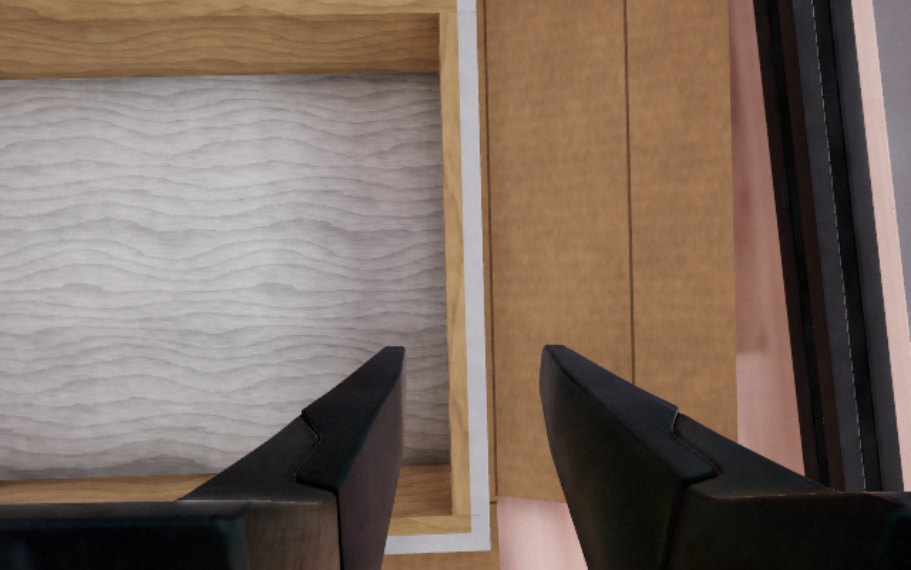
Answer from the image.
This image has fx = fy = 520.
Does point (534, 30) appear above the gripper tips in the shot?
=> Yes.
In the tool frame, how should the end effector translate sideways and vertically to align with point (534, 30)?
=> It's 2.7 cm right and 7.3 cm up.
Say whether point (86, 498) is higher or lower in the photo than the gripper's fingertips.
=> Point (86, 498) is lower in the photo.
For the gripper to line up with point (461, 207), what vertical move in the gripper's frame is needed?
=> 2.5 cm up.
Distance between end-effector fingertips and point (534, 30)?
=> The gap is 12.6 cm.
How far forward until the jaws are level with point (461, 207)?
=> About 4.3 cm along the axis.
